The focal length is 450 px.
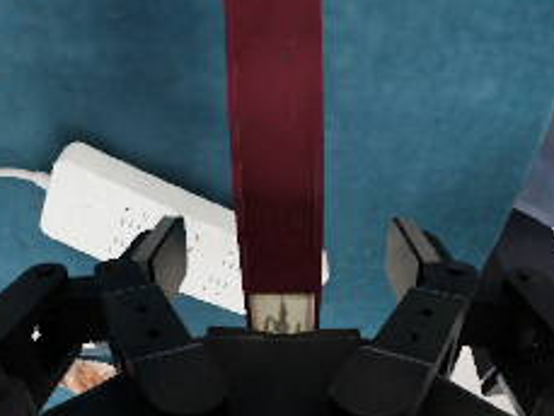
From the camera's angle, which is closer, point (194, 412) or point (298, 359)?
point (194, 412)

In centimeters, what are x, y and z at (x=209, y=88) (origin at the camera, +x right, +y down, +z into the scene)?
(-4.5, -7.8, 28.7)

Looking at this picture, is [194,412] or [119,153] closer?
[194,412]

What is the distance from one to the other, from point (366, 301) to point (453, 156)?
0.183 metres

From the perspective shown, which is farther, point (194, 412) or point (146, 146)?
point (146, 146)

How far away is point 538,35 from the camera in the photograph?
25.1cm

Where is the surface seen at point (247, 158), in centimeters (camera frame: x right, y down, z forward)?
(-0.9, -1.4, 13.1)

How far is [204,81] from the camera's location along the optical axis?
0.928 ft

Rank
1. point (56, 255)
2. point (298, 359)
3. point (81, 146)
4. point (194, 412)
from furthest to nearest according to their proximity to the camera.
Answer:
point (56, 255)
point (81, 146)
point (298, 359)
point (194, 412)

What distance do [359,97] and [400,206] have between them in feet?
0.350

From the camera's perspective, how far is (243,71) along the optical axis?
0.113 meters

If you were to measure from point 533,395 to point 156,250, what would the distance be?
103 millimetres

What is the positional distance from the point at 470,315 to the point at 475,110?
0.756ft

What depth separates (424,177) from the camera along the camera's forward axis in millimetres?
334

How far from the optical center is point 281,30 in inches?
4.15

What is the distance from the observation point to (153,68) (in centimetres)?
27.7

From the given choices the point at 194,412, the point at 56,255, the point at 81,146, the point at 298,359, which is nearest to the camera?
the point at 194,412

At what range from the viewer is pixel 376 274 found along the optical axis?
16.16 inches

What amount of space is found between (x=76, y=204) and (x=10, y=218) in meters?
0.116

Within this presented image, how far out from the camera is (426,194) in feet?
1.132

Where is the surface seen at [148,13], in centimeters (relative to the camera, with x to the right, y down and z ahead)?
(-8.0, -11.9, 25.1)

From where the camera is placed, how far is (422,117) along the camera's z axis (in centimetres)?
29.8

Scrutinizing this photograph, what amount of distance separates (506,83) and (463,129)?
47 mm
